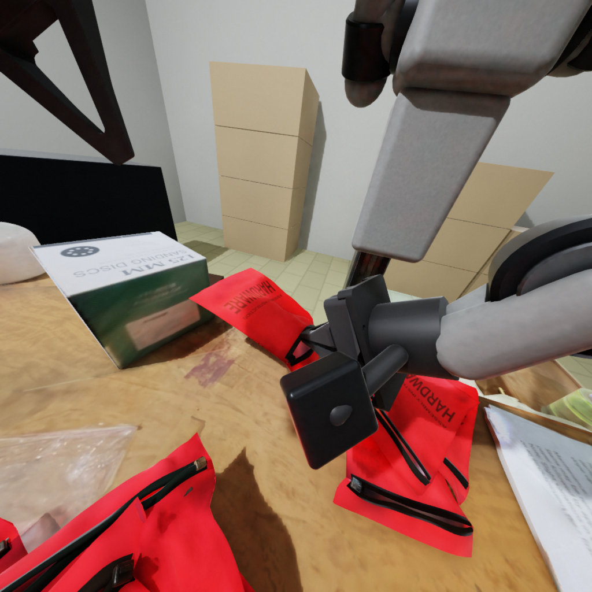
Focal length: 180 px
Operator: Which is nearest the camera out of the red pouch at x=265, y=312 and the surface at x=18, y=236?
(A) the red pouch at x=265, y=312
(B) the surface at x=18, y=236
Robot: (A)
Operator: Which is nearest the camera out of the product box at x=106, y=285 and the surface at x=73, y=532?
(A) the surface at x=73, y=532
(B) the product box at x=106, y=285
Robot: (A)
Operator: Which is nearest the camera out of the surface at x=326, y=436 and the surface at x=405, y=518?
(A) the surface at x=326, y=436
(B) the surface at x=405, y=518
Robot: (A)
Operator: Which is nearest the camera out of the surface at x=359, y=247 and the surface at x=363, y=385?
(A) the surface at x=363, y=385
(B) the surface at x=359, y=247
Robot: (A)
